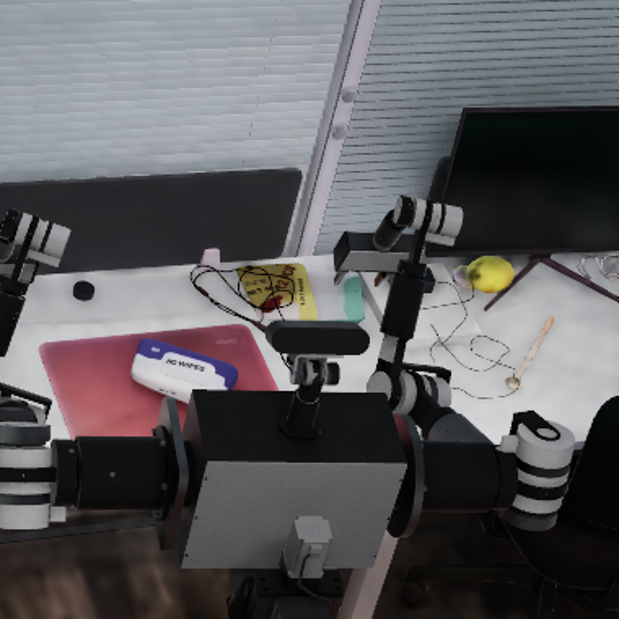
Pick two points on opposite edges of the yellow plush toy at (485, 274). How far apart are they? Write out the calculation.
Physical span ≈ 13.0 cm
Edge pixels: (452, 274), (514, 274)
Span in the image = 514 − 452 = 62 px
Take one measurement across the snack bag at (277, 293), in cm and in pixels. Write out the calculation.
Physical span ≈ 13.1 cm
Edge pixels: (247, 295), (310, 291)
Span in the image = √((310 − 247)² + (295 − 291)²) = 63 px
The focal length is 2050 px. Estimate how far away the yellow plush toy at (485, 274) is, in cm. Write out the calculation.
Distance from the camera = focal length × physical span / span in the image = 2050 × 13.0 / 62 = 429.8 cm
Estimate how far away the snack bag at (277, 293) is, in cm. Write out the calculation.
Distance from the camera = focal length × physical span / span in the image = 2050 × 13.1 / 63 = 426.3 cm
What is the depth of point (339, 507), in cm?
330.5
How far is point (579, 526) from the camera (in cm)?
421.7
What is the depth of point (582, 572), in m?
4.192
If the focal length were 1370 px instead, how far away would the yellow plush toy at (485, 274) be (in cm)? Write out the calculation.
Distance from the camera = focal length × physical span / span in the image = 1370 × 13.0 / 62 = 287.3 cm
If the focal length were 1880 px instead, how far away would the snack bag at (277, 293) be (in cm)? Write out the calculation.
Distance from the camera = focal length × physical span / span in the image = 1880 × 13.1 / 63 = 390.9 cm
